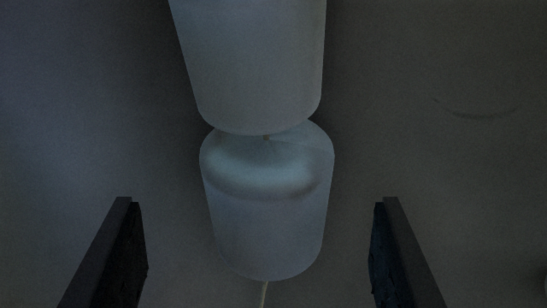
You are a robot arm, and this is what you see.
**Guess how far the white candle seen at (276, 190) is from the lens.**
0.139 m

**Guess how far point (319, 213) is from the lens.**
0.153 m

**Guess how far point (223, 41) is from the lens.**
0.118 m

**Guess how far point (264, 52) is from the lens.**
0.119 m

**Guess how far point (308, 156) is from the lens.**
0.146 m

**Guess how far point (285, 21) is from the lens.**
0.116 m

